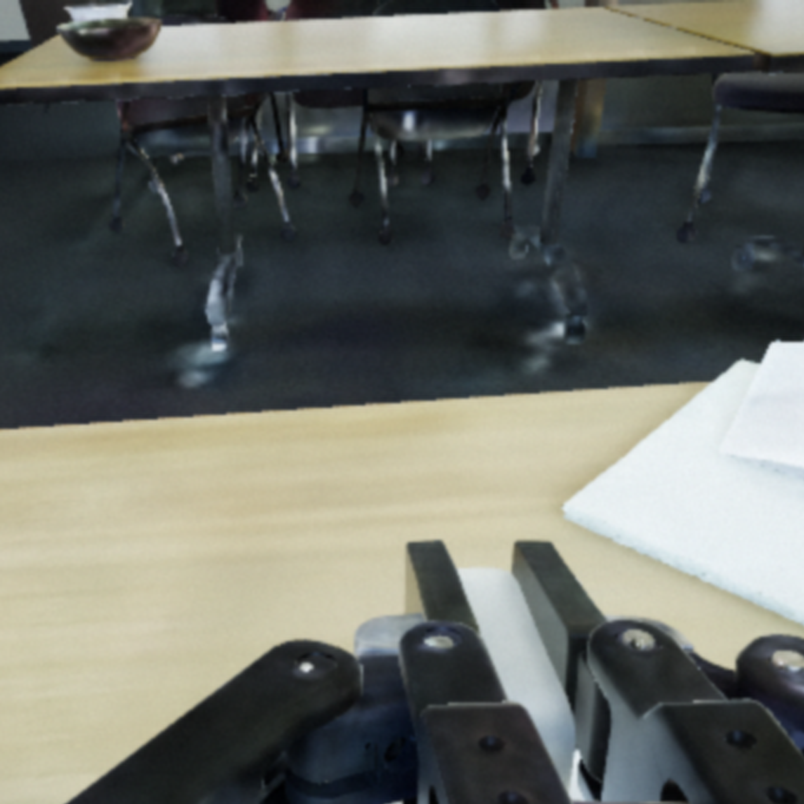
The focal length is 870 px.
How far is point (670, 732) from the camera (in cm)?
9.6
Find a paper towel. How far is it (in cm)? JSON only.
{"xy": [732, 503], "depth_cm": 38.3}
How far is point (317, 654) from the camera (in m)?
0.120
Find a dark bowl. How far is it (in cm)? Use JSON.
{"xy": [109, 36], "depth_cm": 158.8}
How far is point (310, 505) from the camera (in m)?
0.410
